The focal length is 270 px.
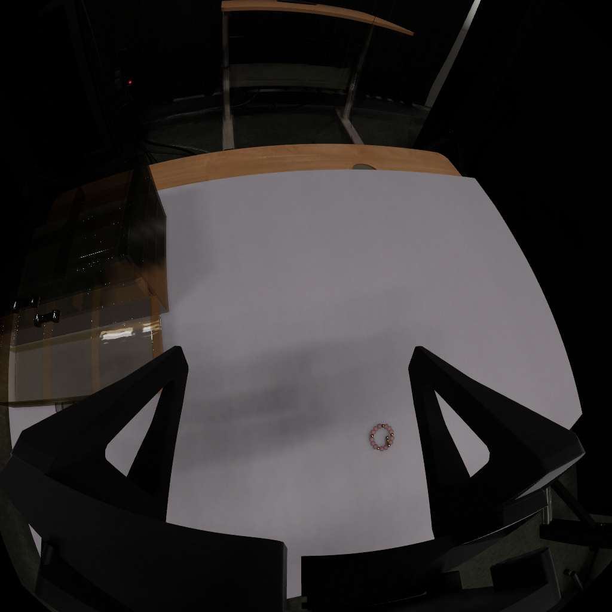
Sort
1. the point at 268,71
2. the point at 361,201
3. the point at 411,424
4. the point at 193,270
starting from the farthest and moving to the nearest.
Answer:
1. the point at 268,71
2. the point at 361,201
3. the point at 193,270
4. the point at 411,424

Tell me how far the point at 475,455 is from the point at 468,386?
256mm

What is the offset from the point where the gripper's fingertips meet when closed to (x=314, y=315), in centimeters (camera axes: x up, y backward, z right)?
(1.2, -16.3, 1.2)

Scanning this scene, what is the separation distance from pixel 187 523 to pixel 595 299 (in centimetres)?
136.1

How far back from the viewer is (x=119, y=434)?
19.6cm

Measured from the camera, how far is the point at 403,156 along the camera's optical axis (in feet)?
1.519

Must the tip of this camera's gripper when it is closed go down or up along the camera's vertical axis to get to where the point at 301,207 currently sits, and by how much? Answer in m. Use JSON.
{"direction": "up", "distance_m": 0.148}

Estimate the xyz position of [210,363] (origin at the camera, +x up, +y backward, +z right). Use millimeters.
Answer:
(-53, -240, -89)

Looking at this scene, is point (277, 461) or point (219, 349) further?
point (219, 349)

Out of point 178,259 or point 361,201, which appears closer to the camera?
point 178,259

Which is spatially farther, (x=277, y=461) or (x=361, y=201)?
(x=361, y=201)

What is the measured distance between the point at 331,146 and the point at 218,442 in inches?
18.93

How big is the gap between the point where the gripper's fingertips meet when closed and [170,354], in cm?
5.2

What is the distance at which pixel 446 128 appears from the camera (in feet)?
3.768

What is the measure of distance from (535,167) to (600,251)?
482 millimetres

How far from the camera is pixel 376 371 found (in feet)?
0.854

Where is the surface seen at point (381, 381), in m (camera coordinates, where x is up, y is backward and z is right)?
(-0.074, -0.257, 0.074)

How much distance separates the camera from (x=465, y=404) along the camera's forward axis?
0.069 m

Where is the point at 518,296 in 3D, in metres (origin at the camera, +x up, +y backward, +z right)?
(0.015, -0.337, 0.330)

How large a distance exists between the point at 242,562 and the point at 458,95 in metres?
1.626

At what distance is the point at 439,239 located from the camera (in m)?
0.350

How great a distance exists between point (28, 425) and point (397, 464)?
400 millimetres

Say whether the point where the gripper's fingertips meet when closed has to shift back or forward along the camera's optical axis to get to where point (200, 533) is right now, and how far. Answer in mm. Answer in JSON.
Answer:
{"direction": "back", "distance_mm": 81}

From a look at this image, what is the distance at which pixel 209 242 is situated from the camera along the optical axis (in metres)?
0.292

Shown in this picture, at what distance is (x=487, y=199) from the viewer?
426 millimetres

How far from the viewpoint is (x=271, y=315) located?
26.8 centimetres

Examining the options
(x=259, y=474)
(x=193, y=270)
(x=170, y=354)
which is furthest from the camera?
(x=193, y=270)
